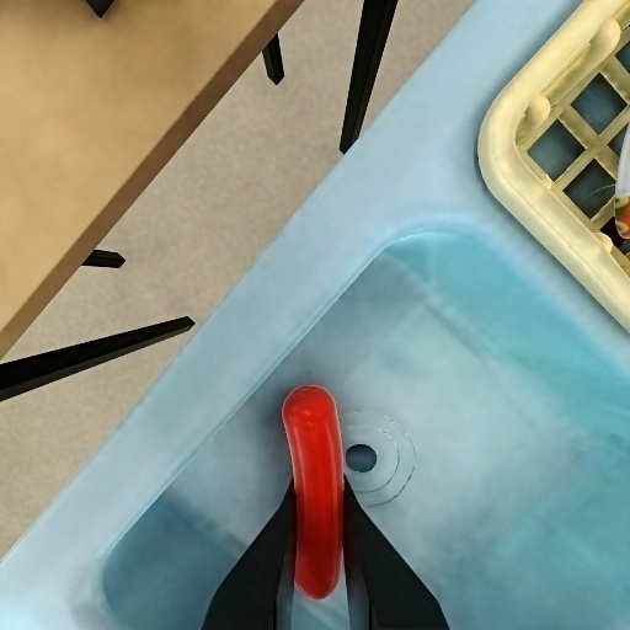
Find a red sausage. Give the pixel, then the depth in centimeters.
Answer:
(315, 561), 13.5 centimeters

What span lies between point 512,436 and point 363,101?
0.663 metres

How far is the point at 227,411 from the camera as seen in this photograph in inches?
3.88

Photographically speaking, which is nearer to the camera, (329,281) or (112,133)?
(329,281)

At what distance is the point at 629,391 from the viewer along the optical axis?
103 millimetres

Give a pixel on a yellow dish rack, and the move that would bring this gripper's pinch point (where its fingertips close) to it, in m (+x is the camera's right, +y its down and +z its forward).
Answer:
(513, 105), offset (0.051, -0.152, -0.081)

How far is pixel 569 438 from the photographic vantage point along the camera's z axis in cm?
15.1

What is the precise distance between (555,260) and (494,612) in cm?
17.3

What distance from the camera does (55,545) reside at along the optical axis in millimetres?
103

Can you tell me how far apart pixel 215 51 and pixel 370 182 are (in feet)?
0.611

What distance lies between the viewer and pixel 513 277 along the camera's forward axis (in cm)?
9.6

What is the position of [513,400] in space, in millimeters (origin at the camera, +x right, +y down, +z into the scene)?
(108, 47, 152)

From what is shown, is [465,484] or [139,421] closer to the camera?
[139,421]

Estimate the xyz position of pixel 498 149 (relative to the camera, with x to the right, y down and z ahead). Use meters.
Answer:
(0.051, -0.046, 0.078)

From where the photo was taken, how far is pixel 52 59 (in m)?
0.187

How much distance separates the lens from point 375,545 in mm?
108

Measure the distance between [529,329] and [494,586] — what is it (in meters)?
0.138

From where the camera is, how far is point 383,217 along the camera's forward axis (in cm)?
8.9

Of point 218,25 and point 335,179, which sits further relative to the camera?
point 218,25
